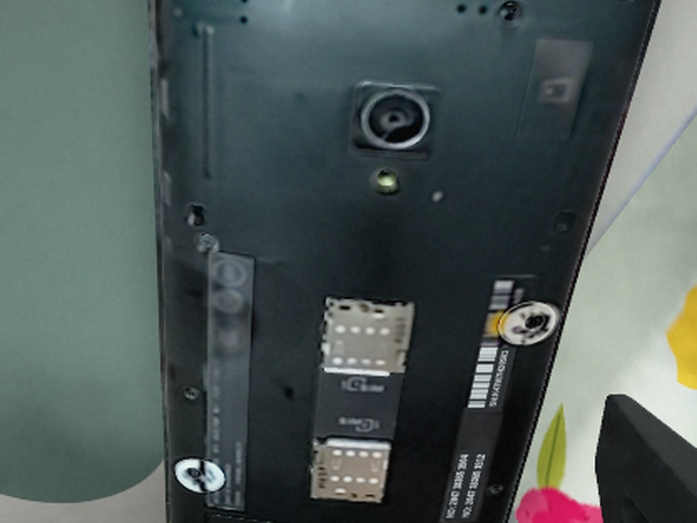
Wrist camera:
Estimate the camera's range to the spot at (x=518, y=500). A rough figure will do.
Close to 50 cm.

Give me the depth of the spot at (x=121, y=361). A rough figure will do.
Roughly 20 cm.

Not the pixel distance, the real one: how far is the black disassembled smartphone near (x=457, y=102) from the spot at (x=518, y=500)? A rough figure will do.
Looks like 38 cm.

